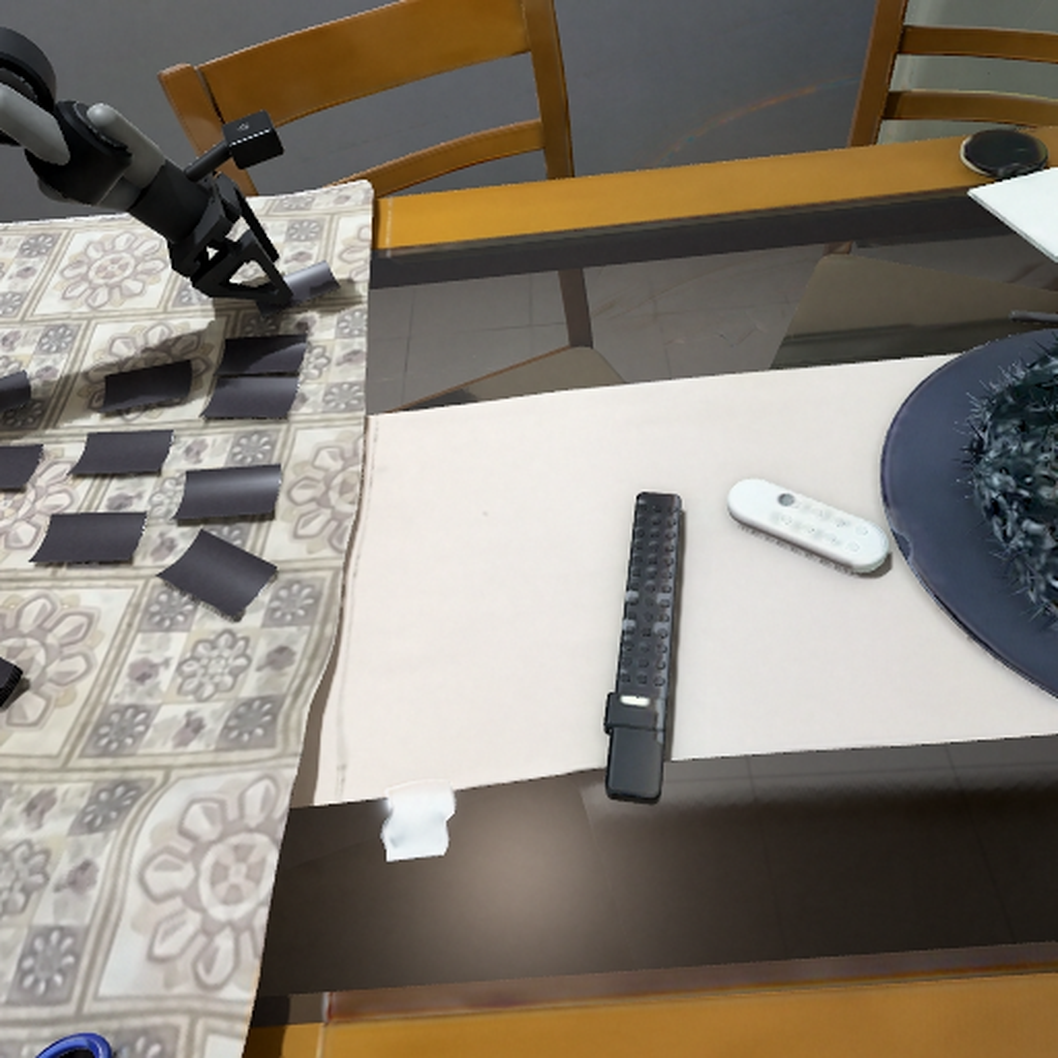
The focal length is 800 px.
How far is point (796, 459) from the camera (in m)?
0.618
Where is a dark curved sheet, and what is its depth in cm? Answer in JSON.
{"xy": [143, 385], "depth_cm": 73.9}
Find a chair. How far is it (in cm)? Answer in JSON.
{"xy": [240, 87], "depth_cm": 87.4}
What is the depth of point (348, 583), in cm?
59.1
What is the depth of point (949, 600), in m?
0.528
